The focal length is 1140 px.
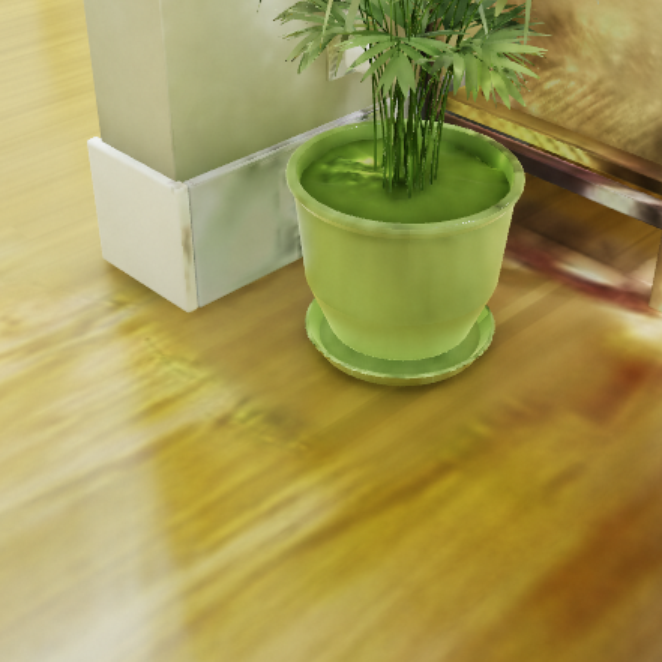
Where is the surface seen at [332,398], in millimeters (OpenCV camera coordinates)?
(1, 59, 1003)

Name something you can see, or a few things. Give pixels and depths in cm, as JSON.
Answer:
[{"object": "small palm", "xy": [448, 195], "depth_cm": 95.7}]

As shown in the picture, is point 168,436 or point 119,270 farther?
point 119,270

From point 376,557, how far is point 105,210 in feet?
1.60

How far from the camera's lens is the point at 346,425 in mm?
973

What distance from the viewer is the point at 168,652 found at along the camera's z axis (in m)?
0.78

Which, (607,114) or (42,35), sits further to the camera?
(42,35)

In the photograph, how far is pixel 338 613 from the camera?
80.7 cm

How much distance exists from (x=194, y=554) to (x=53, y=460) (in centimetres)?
16.4

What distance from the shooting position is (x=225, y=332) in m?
1.09

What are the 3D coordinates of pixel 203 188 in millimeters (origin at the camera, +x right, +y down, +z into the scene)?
(-117, -131, 1052)

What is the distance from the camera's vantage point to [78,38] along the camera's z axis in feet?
5.60

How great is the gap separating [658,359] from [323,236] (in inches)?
13.52

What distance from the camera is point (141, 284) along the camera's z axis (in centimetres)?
115.5

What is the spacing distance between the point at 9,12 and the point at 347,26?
43.35 inches

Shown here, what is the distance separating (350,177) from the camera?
3.226ft

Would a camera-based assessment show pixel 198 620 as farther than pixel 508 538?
No

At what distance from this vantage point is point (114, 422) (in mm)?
979
